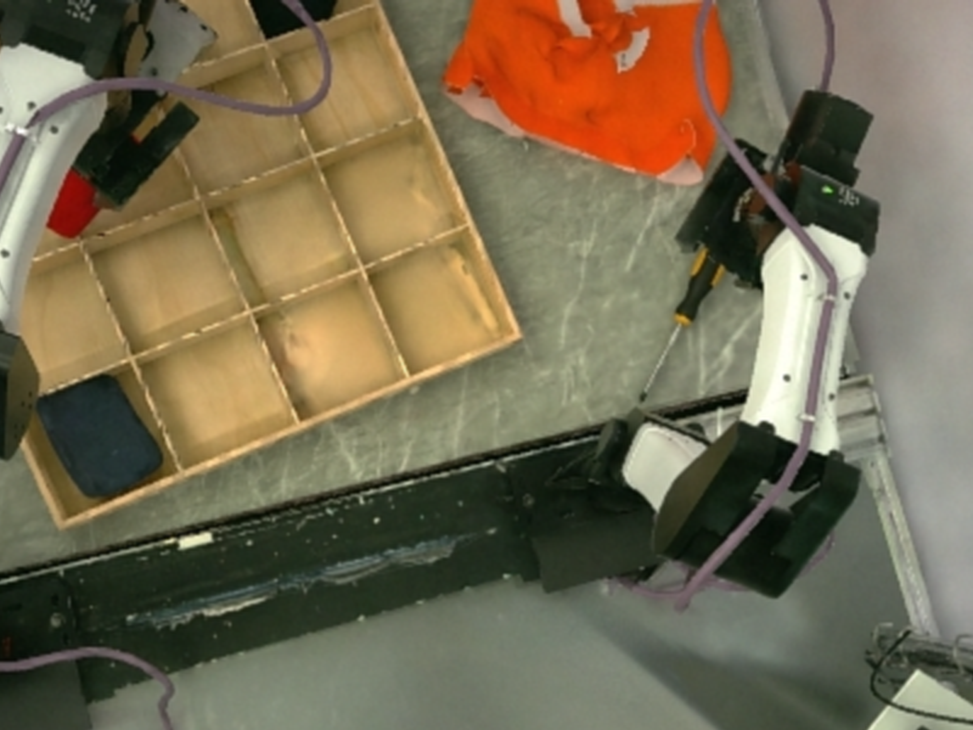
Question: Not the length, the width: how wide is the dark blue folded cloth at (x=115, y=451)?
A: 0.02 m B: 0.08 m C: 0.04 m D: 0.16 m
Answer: B: 0.08 m

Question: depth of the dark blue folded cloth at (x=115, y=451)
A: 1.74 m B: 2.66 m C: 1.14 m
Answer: C: 1.14 m

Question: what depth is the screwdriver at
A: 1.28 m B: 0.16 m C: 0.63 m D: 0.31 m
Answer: A: 1.28 m

